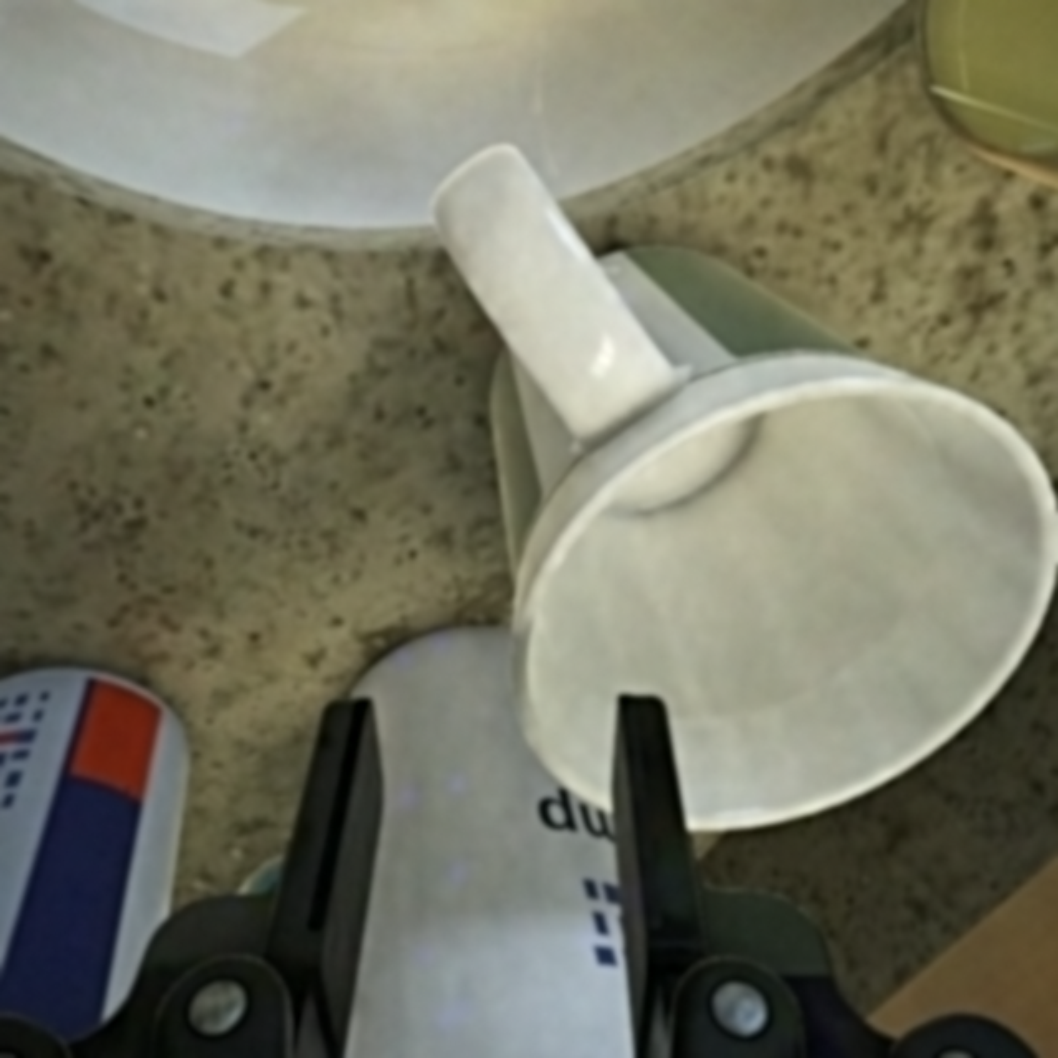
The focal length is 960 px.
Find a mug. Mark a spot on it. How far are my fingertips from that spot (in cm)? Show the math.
Where the fingertips would meet: pixel (495, 745), depth ~ 13.2 cm
Mug: pixel (696, 463), depth ~ 24.7 cm
Forward = object depth - fingertip depth = 24.7 - 13.2 = 11.5 cm
Right of the fingertips ~ 4.8 cm
Down from the fingertips ~ -4.7 cm
Total distance = sqrt(forward**2 + right**2 + down**2) = sqrt(11.5**2 + 4.8**2 + (-4.7)**2) = 13.3 cm
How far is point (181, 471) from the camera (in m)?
0.233
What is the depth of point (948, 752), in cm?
28.1
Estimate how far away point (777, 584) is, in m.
0.218
